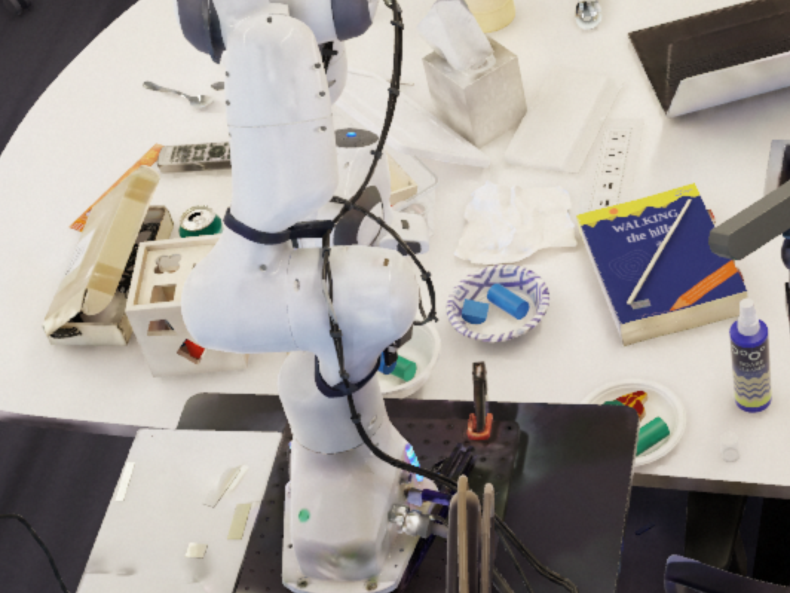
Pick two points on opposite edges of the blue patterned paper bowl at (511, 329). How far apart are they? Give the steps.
Physical size ~ 14.9 cm
Opposite edges: (446, 303), (549, 303)
Apparent size = 549 - 446 = 103 px
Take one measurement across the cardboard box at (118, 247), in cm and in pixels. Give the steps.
Physical size ~ 29.9 cm
Opposite edges: (80, 344), (151, 168)
Apparent size = sqrt((151 - 80)**2 + (344 - 168)**2) = 190 px
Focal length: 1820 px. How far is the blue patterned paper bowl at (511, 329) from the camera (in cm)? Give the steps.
Depth = focal length * physical size / apparent size = 1820 * 14.9 / 103 = 263.3 cm
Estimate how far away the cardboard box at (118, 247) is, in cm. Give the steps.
Depth = focal length * physical size / apparent size = 1820 * 29.9 / 190 = 286.4 cm
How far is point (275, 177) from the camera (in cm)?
185.9
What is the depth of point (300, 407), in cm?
198.9
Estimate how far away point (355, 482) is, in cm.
205.0
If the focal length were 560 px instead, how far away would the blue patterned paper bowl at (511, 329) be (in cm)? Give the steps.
Depth = focal length * physical size / apparent size = 560 * 14.9 / 103 = 81.0 cm
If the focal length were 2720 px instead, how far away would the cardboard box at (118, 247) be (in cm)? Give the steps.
Depth = focal length * physical size / apparent size = 2720 * 29.9 / 190 = 428.0 cm
